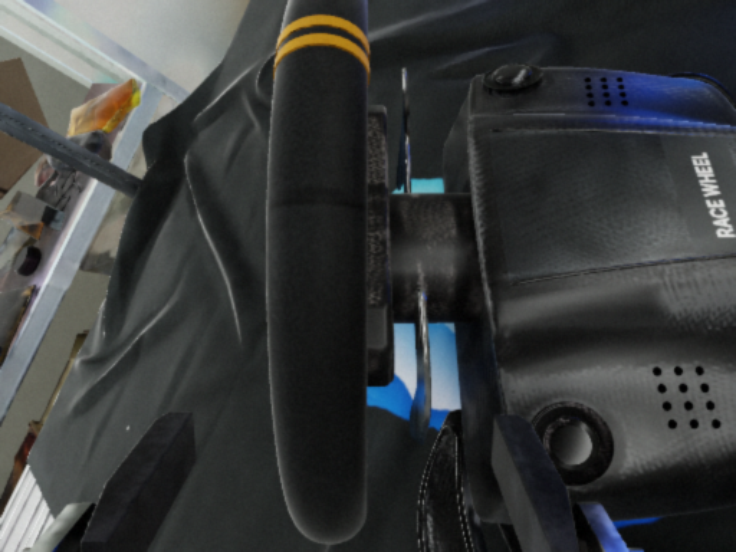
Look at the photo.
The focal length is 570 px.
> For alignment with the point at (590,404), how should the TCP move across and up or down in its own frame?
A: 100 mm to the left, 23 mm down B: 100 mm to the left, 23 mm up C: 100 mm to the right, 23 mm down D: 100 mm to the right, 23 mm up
C
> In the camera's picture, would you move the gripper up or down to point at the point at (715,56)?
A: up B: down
A
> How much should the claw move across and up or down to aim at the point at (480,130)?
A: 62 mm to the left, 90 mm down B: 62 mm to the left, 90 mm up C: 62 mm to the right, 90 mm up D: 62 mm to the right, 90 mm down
C
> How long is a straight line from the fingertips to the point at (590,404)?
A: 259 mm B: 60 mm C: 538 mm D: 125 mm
D
